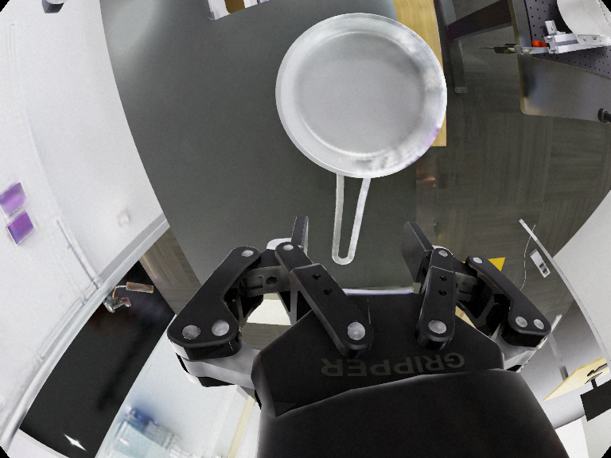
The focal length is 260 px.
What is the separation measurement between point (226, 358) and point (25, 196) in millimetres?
467

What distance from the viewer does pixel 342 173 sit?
19.1 cm

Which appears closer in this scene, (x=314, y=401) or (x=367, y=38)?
(x=314, y=401)

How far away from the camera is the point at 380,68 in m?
0.164

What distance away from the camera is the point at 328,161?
0.632ft

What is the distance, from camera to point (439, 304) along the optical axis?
0.250 feet

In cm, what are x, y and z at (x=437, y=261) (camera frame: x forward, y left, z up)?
(10.8, -6.1, -1.5)

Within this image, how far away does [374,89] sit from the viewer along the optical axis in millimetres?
174

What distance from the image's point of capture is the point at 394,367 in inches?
2.38

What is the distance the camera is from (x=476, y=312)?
0.105 meters

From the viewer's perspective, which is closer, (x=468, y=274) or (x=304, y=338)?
(x=304, y=338)

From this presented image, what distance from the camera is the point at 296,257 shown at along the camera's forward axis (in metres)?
0.108

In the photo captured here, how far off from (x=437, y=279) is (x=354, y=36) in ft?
0.575

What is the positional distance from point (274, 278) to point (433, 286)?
0.070 meters

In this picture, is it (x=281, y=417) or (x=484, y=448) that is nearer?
(x=484, y=448)

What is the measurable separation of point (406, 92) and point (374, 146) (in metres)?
0.053

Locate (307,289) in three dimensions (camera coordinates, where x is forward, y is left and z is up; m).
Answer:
(0.084, -0.001, -0.020)

